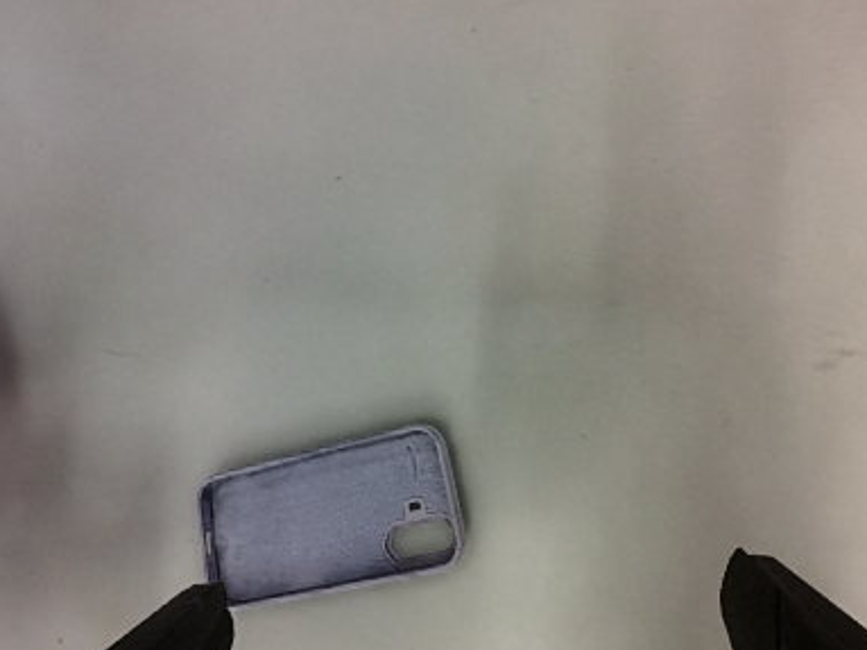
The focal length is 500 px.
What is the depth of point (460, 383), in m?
0.28
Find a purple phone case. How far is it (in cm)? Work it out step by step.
Location: (306, 533)
Endpoints: (313, 448), (342, 591)
Size in pixels = √((342 − 313)² + (591 − 448)²) = 146 px
Real size ≈ 7.6 cm
Depth = focal length × real size / size in pixels = 500 × 7.6 / 146 = 26.0 cm
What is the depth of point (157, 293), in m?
0.33
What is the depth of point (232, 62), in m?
0.35
